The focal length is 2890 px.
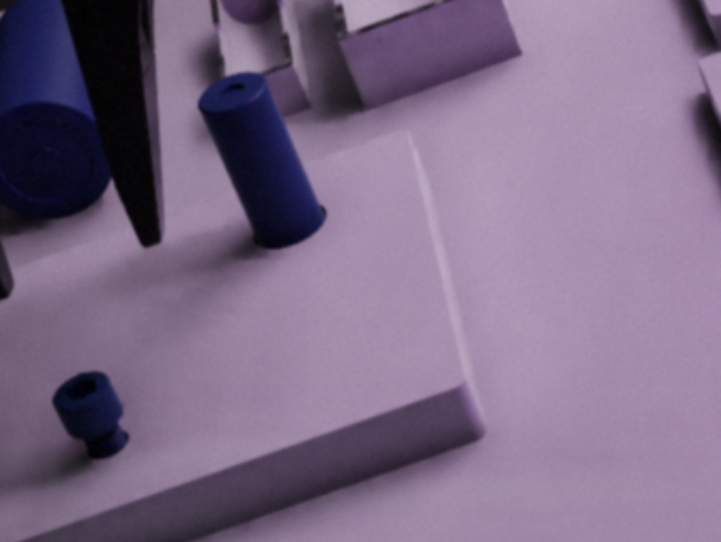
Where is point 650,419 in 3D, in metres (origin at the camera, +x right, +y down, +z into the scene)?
(0.056, 0.028, 0.552)

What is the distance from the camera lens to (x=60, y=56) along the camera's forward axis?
70.0 cm

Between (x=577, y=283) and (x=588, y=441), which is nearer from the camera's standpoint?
(x=588, y=441)

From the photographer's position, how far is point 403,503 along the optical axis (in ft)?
1.830

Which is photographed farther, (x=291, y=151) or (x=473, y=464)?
(x=291, y=151)

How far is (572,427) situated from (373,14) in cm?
18.7

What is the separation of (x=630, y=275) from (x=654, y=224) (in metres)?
0.017

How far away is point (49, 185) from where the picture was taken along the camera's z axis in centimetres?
69.3

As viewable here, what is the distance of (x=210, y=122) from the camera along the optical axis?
610 millimetres

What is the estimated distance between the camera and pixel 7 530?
0.572 m

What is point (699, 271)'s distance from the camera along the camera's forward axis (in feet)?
1.925

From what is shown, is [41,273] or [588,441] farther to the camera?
[41,273]

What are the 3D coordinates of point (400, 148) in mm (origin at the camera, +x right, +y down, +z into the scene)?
(9, -27, 641)

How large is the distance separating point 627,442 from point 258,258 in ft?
0.363

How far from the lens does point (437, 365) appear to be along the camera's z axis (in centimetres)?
56.7

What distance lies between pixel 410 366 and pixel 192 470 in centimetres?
4.8

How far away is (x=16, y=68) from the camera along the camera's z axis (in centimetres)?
69.7
